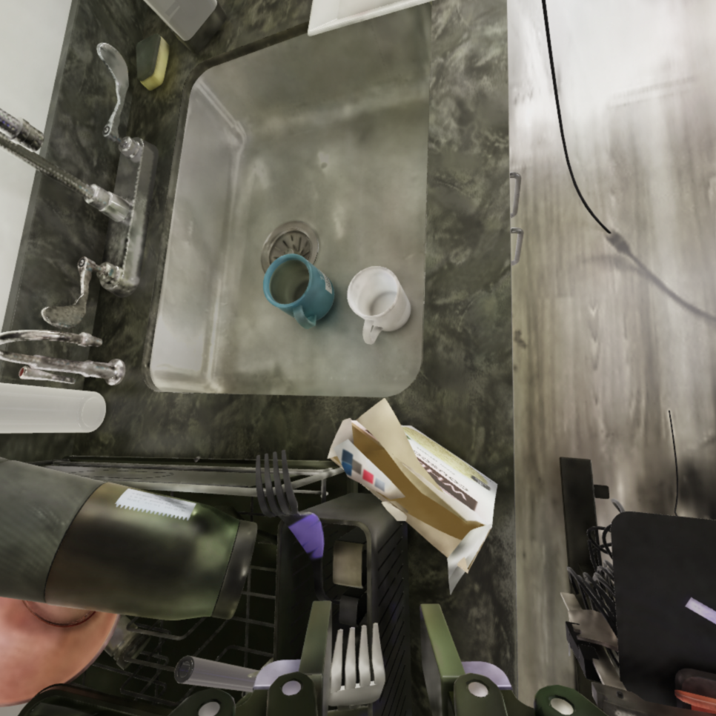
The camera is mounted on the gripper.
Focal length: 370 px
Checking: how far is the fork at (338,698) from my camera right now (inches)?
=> 7.1 in
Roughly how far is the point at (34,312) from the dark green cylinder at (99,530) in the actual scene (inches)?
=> 16.7 in
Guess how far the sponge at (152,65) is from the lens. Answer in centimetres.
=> 59.5 cm
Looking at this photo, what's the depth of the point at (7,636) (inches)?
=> 11.7 in
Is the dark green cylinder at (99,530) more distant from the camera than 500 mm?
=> Nope
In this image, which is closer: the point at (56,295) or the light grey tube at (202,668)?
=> The light grey tube at (202,668)
